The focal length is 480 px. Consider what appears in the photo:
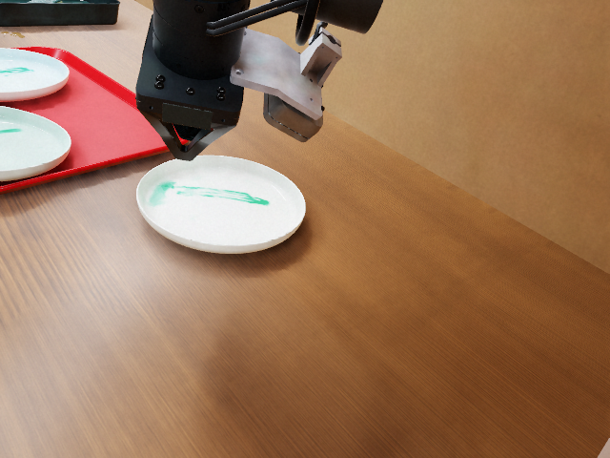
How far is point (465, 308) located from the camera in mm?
487

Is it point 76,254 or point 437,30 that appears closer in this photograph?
point 76,254

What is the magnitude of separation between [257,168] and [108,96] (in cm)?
30.3

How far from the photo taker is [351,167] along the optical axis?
2.301 ft

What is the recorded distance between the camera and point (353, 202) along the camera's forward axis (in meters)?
0.619

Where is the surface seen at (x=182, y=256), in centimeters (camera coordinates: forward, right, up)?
(47.3, -12.1, -2.7)

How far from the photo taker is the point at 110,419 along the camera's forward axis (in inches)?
12.75

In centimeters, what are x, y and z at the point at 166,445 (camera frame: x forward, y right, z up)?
(31.6, -9.2, -14.3)

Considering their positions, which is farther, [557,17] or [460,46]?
[460,46]

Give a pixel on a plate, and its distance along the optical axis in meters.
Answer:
(39, 68), 0.765 meters

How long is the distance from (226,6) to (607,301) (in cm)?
51.7

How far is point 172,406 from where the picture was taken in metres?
0.340

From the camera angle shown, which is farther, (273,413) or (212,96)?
(273,413)

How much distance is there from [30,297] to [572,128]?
603 millimetres

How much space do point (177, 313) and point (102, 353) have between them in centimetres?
6.8

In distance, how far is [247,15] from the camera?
268 millimetres

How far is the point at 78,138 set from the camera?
61.7cm

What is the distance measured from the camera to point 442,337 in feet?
1.466
